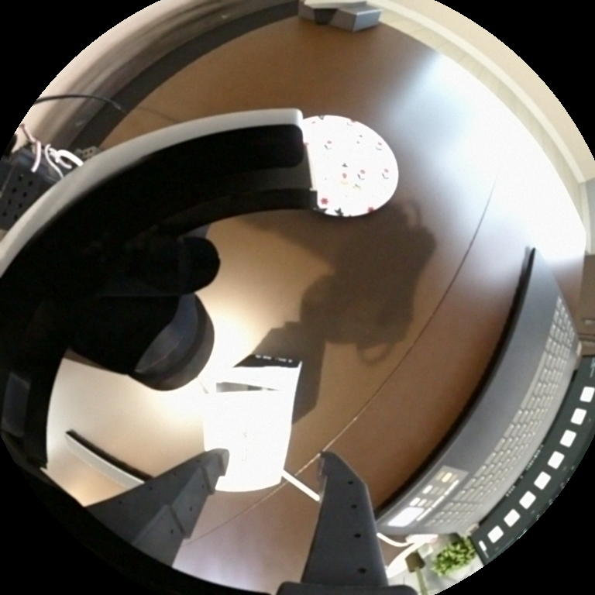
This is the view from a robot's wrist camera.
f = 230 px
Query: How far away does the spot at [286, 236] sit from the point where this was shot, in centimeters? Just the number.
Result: 15.4
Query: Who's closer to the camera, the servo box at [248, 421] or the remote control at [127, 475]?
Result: servo box
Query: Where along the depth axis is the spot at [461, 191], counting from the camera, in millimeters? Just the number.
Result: 160
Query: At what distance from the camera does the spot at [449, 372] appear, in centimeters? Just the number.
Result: 15.8
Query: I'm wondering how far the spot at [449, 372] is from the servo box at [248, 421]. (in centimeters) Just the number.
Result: 17.1
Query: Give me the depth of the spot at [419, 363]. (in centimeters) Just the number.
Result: 15.7
